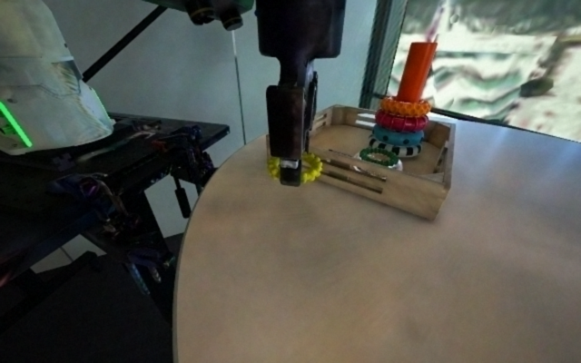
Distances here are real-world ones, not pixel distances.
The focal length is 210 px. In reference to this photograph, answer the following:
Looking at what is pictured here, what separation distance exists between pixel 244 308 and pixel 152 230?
51.3 cm

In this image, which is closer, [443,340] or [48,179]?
[443,340]

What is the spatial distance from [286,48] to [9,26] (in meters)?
0.444

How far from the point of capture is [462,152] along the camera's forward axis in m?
0.468

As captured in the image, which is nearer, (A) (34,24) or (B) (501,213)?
(B) (501,213)

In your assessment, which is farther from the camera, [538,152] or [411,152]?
[538,152]

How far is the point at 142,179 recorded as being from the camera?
1.269ft

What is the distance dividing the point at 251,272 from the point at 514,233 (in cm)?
32.0

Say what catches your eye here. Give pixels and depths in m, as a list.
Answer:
- yellow green ring (314,161): 0.263 m
- orange ring (409,111): 0.374 m
- ring holder (408,83): 0.376 m
- blue ring (378,132): 0.423 m
- magenta ring (390,118): 0.395 m

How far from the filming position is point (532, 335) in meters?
0.170

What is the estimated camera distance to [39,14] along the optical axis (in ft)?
1.085

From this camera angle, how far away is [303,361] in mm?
153

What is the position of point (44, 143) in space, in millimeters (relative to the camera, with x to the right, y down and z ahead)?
(-433, -66, 375)

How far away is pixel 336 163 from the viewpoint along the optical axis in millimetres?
333

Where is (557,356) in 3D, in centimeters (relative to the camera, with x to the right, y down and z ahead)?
(19.9, 13.0, 15.9)

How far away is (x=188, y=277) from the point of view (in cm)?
20.6

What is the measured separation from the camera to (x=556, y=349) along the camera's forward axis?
0.162 metres

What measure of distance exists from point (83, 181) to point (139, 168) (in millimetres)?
141
